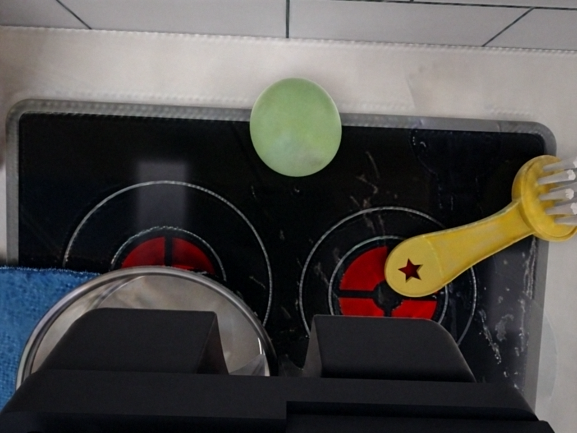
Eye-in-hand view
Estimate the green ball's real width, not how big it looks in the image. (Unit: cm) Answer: 3.8 centimeters
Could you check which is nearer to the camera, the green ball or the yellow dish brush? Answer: the green ball
